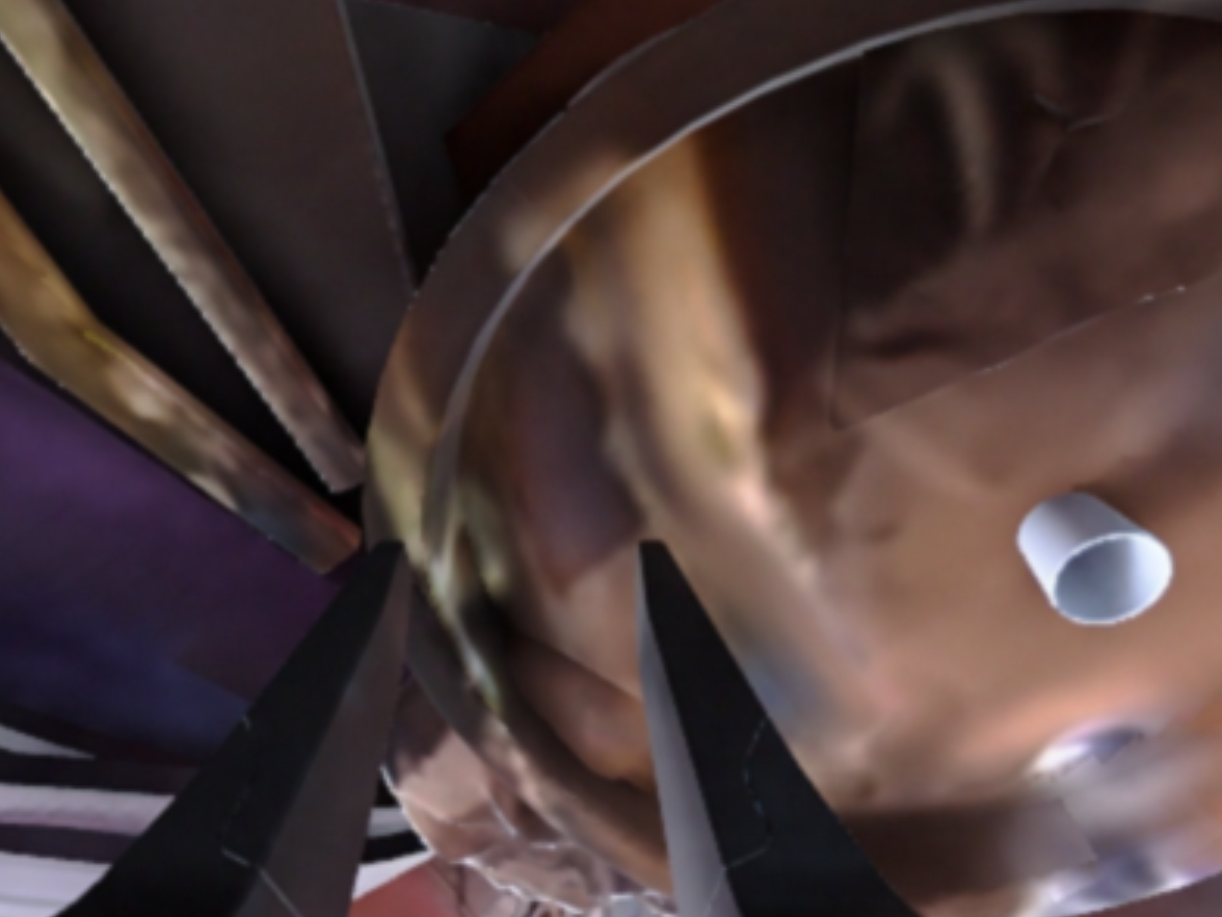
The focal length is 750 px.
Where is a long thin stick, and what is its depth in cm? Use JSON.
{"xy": [48, 45], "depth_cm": 15.9}
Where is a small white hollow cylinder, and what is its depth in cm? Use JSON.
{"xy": [1073, 566], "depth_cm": 16.2}
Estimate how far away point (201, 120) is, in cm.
17.7
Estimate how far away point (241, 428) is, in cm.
21.4
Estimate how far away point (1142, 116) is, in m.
0.120
